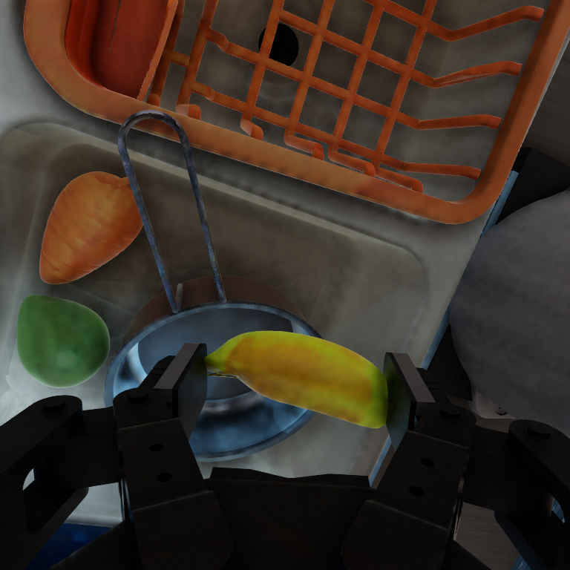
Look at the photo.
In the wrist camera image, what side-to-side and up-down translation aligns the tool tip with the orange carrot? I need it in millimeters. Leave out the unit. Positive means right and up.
(-77, 46)
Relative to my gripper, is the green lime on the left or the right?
left
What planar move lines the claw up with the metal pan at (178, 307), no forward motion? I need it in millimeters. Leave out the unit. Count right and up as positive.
(-44, 19)
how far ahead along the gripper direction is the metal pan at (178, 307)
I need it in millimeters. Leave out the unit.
17
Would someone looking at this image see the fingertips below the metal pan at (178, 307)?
yes
